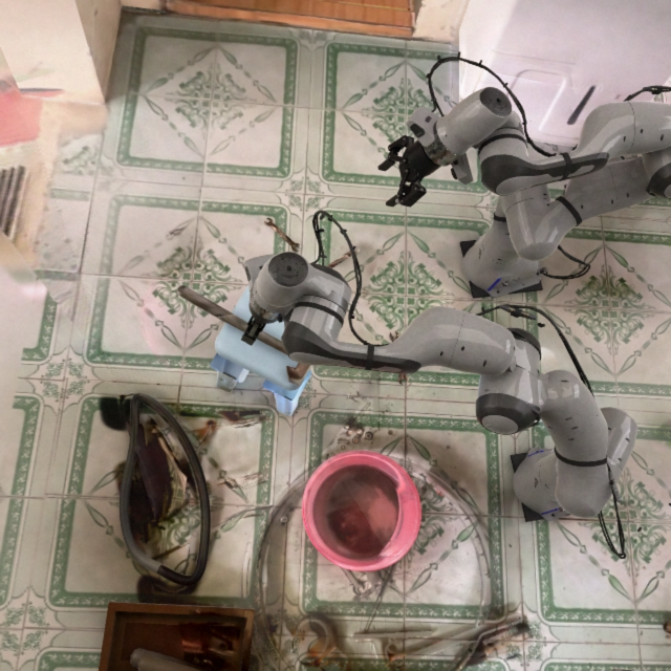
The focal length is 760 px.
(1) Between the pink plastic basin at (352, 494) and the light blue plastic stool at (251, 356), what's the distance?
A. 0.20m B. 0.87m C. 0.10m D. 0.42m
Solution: D.
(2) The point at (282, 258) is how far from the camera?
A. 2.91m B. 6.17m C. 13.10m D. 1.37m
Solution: D.
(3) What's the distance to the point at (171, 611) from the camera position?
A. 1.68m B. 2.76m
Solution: A.
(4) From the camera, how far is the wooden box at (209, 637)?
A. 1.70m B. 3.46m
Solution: A.
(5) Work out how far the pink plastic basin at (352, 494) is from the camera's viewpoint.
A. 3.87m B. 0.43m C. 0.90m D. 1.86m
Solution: D.
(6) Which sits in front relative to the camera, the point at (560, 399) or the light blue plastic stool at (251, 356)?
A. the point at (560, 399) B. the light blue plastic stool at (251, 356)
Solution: A.
